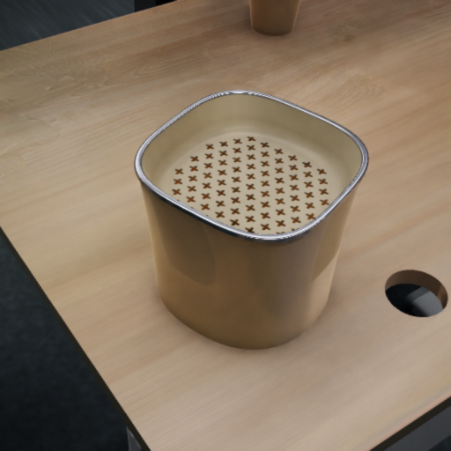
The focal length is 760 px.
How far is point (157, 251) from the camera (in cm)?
55.5
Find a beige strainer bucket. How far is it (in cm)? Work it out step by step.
Location: (269, 306)
Edge pixels: (154, 265), (334, 267)
Size in pixels = √((334 − 154)² + (267 − 265)²) = 180 px
Real size ≈ 13.2 cm
Distance = focal length × real size ÷ size in pixels = 760 × 13.2 ÷ 180 = 55.7 cm
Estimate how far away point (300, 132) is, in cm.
57.9
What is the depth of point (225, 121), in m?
0.591
